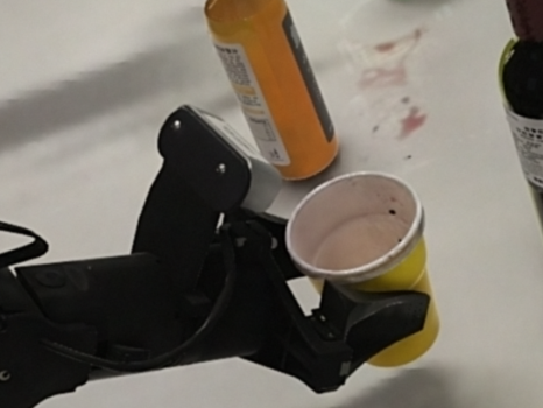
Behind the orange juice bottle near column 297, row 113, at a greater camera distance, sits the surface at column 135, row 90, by 17.7 cm.
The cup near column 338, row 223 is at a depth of 83.8 cm.
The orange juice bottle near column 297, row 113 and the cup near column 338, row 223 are 18.4 cm apart.
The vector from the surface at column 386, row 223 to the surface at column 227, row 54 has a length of 19.8 cm.
